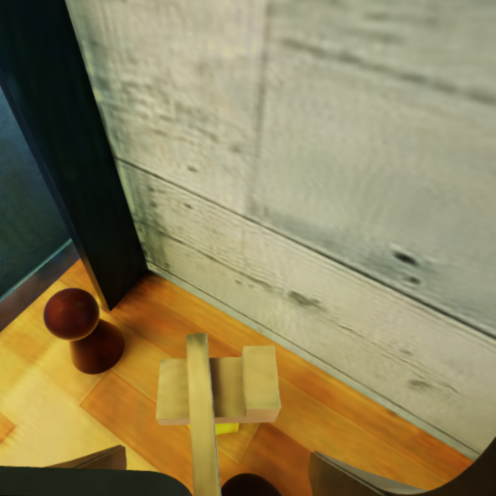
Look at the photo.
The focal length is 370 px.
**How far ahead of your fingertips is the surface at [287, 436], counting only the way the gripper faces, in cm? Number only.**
6.9

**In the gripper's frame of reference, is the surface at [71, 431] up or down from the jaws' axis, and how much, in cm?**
down: 6.4

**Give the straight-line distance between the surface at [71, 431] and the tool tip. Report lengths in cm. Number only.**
13.5

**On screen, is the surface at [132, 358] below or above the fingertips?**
above

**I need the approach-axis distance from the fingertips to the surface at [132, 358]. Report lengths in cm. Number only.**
11.0

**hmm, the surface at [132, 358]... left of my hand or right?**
left

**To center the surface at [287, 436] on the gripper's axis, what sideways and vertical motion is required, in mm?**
right: 41, down: 65

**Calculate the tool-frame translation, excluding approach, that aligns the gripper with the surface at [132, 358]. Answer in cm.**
left: 6.6, down: 3.8

